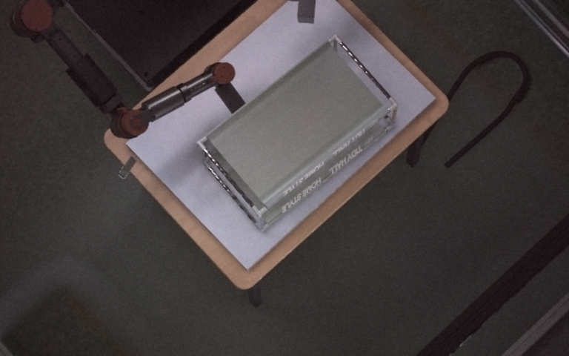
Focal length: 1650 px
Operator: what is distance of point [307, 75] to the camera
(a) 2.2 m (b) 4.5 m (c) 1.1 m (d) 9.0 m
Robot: b
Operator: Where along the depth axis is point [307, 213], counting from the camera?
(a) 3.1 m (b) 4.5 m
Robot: b
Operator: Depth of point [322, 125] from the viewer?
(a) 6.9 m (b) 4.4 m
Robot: b
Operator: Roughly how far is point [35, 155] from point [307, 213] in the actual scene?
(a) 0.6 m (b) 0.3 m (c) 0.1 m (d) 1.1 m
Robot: d
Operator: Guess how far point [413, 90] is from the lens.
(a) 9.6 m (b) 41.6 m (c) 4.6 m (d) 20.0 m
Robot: c
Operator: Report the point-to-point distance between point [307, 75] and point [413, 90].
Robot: 0.4 m.
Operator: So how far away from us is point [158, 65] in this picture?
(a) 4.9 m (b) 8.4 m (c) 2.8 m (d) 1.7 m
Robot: a
